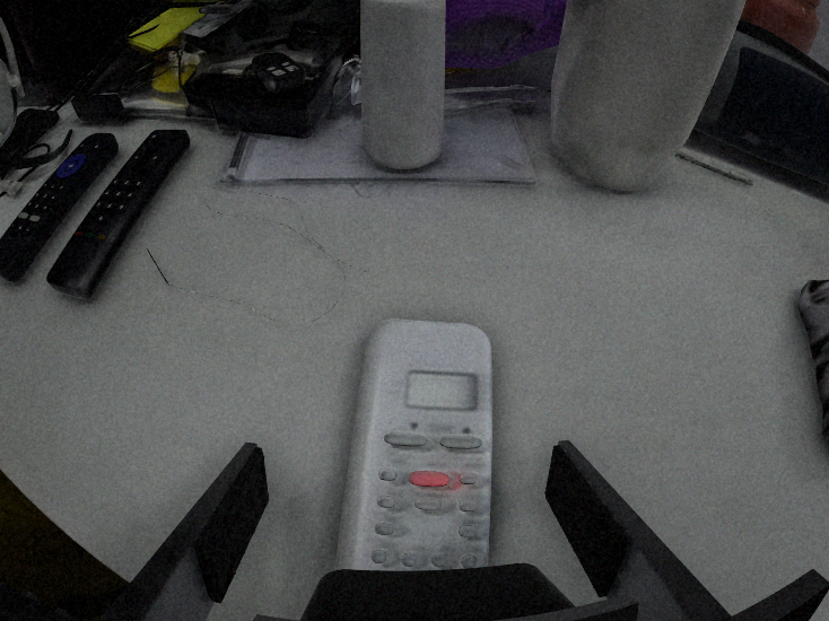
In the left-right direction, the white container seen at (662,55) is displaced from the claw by 13 cm right.
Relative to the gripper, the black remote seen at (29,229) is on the left.
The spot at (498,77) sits 32 cm from the gripper's fingertips.
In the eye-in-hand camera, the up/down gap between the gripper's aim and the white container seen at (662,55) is 17 cm up.
